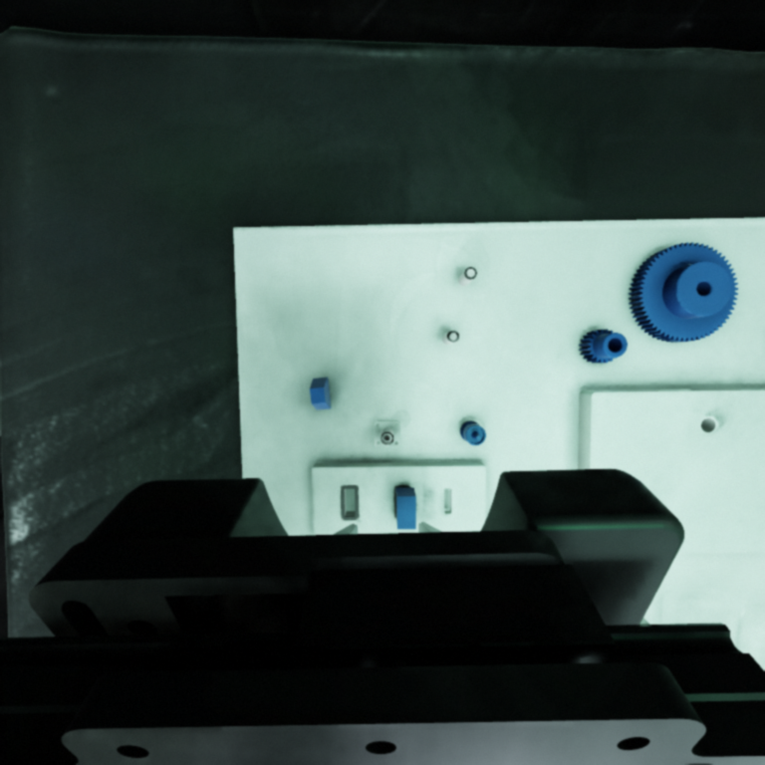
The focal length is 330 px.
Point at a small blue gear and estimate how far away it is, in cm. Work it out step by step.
Position in the image: (611, 347)
Edge pixels: (600, 329), (605, 362)
Apparent size = √((605 - 600)² + (362 - 329)²) = 33 px
Physical size ≈ 2.1 cm
Distance = focal length × physical size / apparent size = 330 × 2.1 / 33 = 21.0 cm
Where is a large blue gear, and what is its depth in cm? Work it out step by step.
Position in the image: (693, 308)
Edge pixels: (673, 246), (692, 340)
Apparent size = √((692 - 673)² + (340 - 246)²) = 96 px
Physical size ≈ 6.1 cm
Distance = focal length × physical size / apparent size = 330 × 6.1 / 96 = 21.0 cm
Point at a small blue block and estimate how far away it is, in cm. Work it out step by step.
Position in the image: (319, 388)
Edge pixels: (318, 377), (321, 409)
Apparent size = √((321 - 318)² + (409 - 377)²) = 32 px
Physical size ≈ 2.0 cm
Distance = focal length × physical size / apparent size = 330 × 2.0 / 32 = 20.6 cm
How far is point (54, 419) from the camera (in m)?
0.24
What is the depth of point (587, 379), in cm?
22.6
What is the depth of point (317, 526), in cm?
22.5
